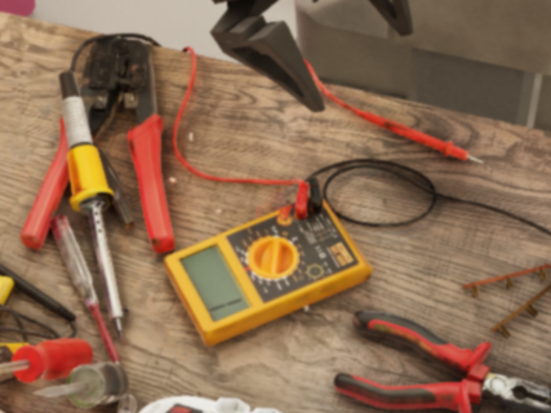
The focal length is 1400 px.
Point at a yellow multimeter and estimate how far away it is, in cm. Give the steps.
Pixel: (267, 288)
Edge pixels: (187, 311), (342, 226)
Apparent span = sqrt((342 - 187)**2 + (311 - 226)**2) = 177 px
True span ~ 12.7 cm
Depth = focal length * true span / apparent span = 1400 * 12.7 / 177 = 100.5 cm
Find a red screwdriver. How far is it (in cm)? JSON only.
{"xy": [48, 365], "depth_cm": 89.4}
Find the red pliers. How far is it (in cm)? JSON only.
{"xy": [502, 389], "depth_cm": 91.8}
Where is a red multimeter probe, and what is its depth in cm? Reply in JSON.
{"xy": [453, 150], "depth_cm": 103.6}
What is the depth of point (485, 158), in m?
1.040
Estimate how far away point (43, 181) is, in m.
1.034
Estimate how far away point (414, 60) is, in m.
1.377
